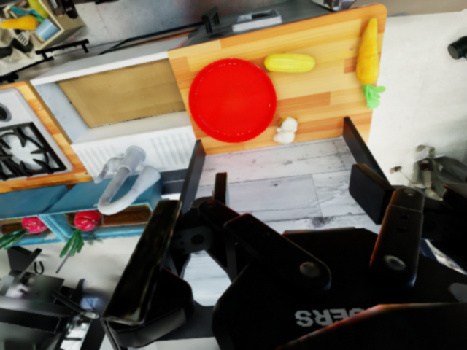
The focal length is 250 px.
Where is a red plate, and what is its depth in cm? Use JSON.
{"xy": [233, 110], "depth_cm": 54.3}
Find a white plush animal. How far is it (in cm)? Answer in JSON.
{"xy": [284, 138], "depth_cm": 54.4}
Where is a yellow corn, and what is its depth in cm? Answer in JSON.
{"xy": [292, 66], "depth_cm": 45.5}
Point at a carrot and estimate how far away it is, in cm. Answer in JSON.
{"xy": [365, 75], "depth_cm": 45.3}
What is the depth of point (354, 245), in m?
0.091
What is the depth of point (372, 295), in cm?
7.2
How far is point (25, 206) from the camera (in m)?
0.596
